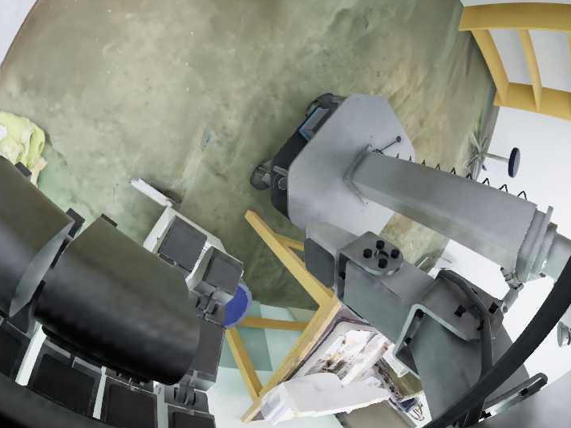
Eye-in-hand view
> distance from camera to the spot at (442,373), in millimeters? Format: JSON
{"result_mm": 63}
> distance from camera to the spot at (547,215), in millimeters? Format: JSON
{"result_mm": 350}
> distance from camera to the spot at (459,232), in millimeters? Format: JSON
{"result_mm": 558}
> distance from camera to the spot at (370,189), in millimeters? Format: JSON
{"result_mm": 834}
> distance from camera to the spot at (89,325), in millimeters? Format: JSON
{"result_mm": 23}
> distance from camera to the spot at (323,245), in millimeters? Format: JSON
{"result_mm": 119}
